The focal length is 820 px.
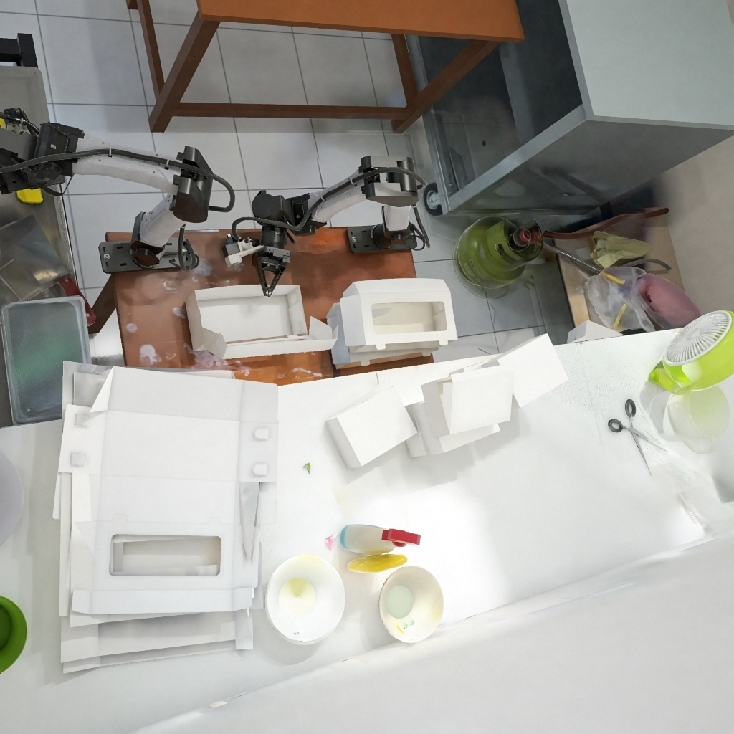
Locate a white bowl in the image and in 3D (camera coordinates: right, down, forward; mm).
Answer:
(411, 606), at (96, 520, 1777)

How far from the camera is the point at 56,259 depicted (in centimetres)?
167.9

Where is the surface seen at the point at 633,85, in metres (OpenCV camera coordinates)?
(0.768, -0.811, 2.360)

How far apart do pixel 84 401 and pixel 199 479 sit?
0.255 meters

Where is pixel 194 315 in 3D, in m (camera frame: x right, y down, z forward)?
(-0.386, -0.116, 1.833)

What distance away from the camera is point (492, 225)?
3.035 metres

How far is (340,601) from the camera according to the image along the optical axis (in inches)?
65.51

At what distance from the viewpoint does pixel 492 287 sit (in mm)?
3089

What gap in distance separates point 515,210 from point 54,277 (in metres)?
1.876

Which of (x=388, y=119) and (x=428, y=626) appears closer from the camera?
(x=428, y=626)

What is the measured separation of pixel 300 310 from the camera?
1932mm

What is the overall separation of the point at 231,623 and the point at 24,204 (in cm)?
97.0

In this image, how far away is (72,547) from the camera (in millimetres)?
1414

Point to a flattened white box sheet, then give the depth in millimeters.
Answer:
(184,445), 1556 millimeters

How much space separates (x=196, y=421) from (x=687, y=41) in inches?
76.87

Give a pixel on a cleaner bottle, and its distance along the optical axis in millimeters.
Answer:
(369, 537), 1646 millimeters

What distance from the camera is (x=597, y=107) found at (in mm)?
2276

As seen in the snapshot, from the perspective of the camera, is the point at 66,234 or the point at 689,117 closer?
the point at 66,234

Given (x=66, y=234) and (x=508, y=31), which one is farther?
(x=508, y=31)

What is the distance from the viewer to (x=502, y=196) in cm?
287.3
